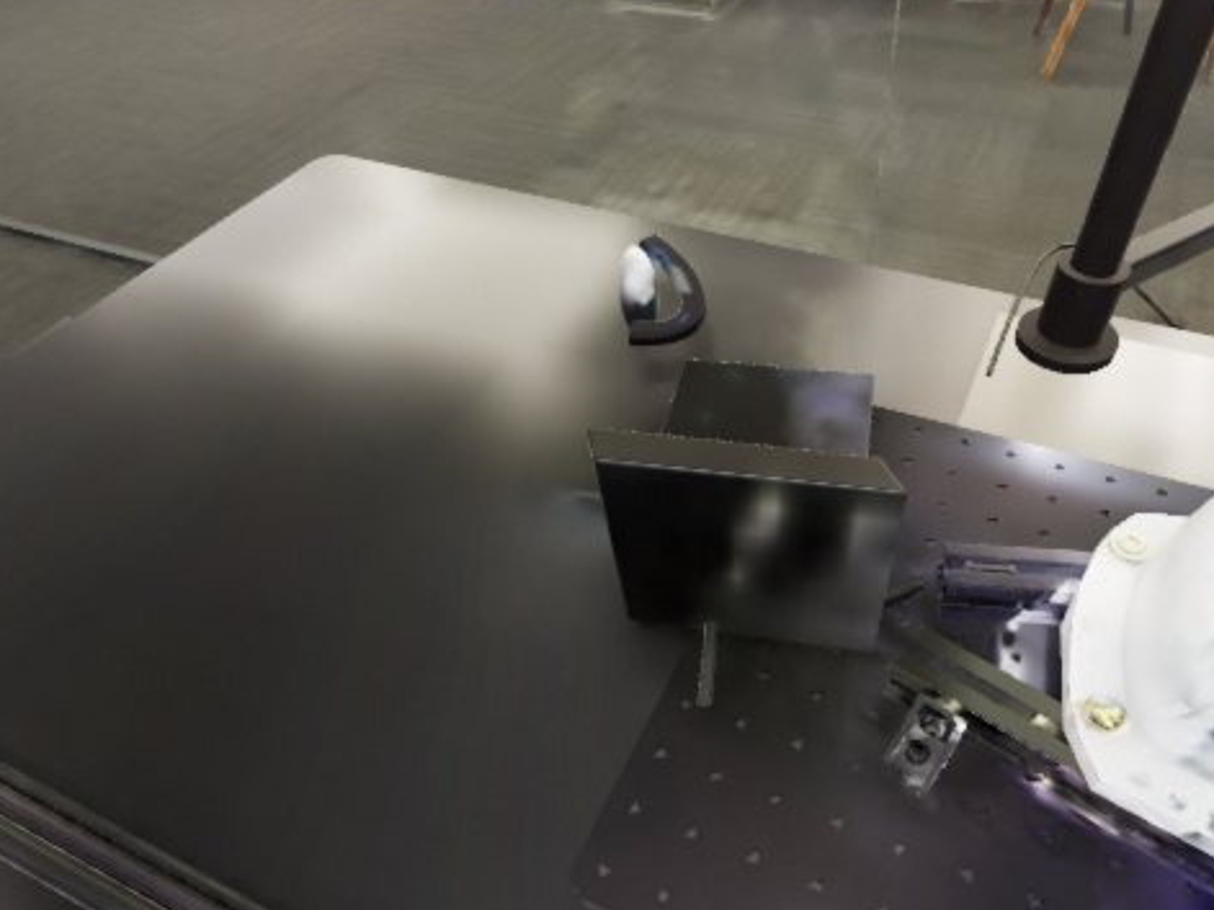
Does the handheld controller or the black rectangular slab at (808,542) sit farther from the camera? The more distant is the handheld controller.
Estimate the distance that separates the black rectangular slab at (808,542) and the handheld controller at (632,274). I'd say 27.2 centimetres.
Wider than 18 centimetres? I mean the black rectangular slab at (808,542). no
